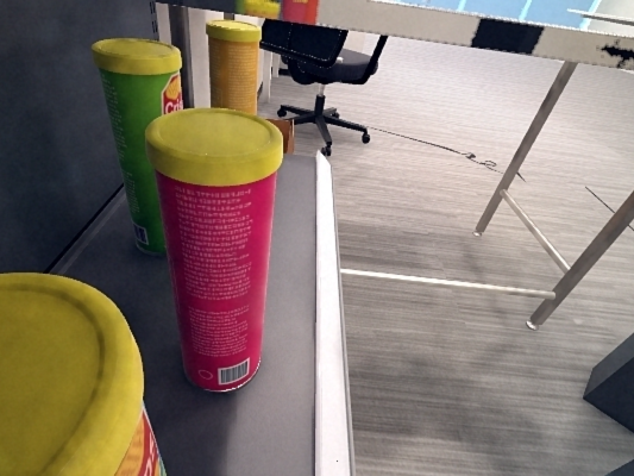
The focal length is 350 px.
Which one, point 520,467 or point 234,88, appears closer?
point 234,88

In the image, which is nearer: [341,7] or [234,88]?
[234,88]

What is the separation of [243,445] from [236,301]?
4.76 inches

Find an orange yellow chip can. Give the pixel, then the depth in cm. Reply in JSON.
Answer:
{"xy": [238, 79], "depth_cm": 46.2}

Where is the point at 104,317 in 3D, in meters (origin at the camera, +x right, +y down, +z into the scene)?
(-0.053, 0.020, 0.084)

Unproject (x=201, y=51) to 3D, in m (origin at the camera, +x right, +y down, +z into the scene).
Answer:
(-0.361, -0.579, 1.074)

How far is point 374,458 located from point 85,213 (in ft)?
2.471

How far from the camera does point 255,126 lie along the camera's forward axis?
0.644 ft

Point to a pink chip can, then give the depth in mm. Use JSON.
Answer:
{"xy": [215, 286], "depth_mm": 208}

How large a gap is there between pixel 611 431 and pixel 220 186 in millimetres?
1211

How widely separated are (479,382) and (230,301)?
0.971 m

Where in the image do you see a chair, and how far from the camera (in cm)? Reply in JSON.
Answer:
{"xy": [326, 44], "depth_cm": 162.4}

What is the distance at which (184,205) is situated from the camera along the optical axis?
0.570 ft

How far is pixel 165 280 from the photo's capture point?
1.225ft

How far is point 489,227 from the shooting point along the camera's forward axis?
1.620 meters

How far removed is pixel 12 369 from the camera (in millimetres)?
72

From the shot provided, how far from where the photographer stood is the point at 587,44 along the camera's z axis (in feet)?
2.042

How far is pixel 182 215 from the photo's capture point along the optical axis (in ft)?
0.586

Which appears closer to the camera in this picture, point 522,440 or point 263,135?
point 263,135

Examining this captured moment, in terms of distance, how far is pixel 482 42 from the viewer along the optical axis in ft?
2.020
